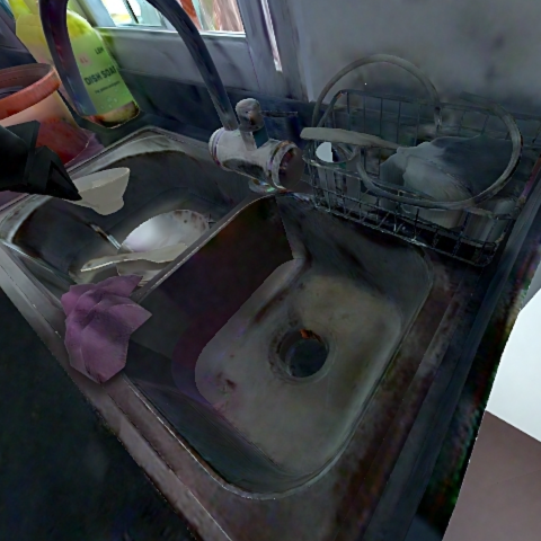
(1) Does the wire dish basket near (497, 108) sit beyond the 10 centimeters mark from the camera?
Solution: yes
(2) Does the spot at pixel (530, 184) sit beyond the 12 centimeters mark from the camera?
Solution: yes
(3) Does the spot at pixel (63, 301) sit beyond the 90 centimeters mark from the camera?
Solution: no
(4) Does the spot at pixel (135, 382) sit beyond the 80 centimeters mark from the camera?
Solution: no
(5) Does the tap handle near (254, 114) sit beyond the 80 centimeters mark from the camera?
Solution: no
(6) Does the pink cloth near (86, 336) sit beyond the 76 centimeters mark from the camera?
Solution: no
(7) At what distance from the camera does the small white bowl near (111, 193) appear?
Solution: 54.2 centimeters
(8) Give me the range from the camera to the spot at pixel (187, 352).
Solution: 48.2 centimeters
